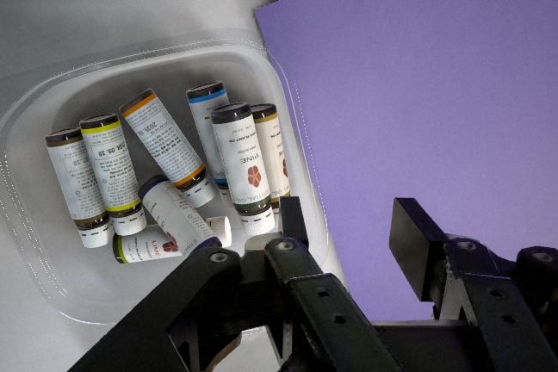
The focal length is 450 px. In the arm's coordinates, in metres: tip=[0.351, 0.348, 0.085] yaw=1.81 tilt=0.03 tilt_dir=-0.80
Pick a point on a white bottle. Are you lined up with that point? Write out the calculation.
White bottle: at (119, 196)
Spot straight below the gripper: (313, 132)
Offset right in the picture ≈ -0.124 m
Offset up in the picture ≈ -0.037 m
Picture right, in the arm's axes = (cos(yaw), sin(yaw)) = (cos(1.81), sin(1.81)) = (-0.237, 0.972)
Picture up, in the arm's axes = (-sin(yaw), cos(yaw)) = (-0.972, -0.237)
Move = offset right × picture right + offset up × picture up = -0.124 × (-0.237, 0.972) + (-0.037) × (-0.972, -0.237) = (0.065, -0.112) m
Goal = tip + move = (0.351, 0.348) + (0.065, -0.112) = (0.416, 0.236) m
Length of the move = √(0.065² + (-0.112)²) = 0.129 m
Lined up (within 0.02 m)? 0.129 ≥ 0.02, so no
